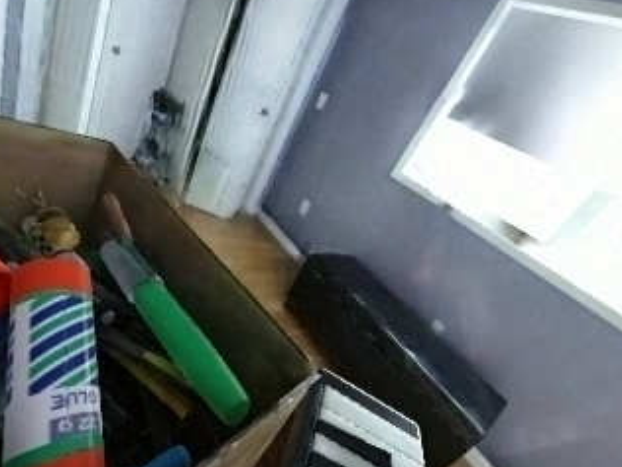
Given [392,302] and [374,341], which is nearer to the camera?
[374,341]

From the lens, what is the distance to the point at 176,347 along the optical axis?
138 millimetres

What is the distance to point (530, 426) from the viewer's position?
1.360 meters

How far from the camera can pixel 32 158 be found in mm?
217

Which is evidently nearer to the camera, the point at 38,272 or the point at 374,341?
the point at 38,272

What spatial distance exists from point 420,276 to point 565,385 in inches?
32.99

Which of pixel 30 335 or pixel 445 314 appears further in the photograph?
pixel 445 314

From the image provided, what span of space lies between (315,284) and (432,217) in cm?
79.8

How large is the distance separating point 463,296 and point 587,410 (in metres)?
0.691

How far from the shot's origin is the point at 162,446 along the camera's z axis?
5.70 inches

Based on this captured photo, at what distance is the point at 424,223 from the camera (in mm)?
1848

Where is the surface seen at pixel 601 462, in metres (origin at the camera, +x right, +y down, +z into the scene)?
(1.250, 0.988, 1.175)

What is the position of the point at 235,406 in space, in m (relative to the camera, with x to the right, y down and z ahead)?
(-0.028, 0.069, 0.118)

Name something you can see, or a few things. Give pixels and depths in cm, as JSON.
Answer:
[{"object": "green highlighter", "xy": [162, 310], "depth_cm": 15.1}, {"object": "long black box", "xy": [329, 304], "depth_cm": 171.0}, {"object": "glue stick", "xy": [71, 462], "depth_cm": 9.8}]

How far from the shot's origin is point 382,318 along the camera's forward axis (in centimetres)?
152.9

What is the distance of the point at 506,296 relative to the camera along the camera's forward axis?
1496mm

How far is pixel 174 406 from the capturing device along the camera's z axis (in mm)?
147

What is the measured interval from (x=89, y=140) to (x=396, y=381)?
1.500 metres
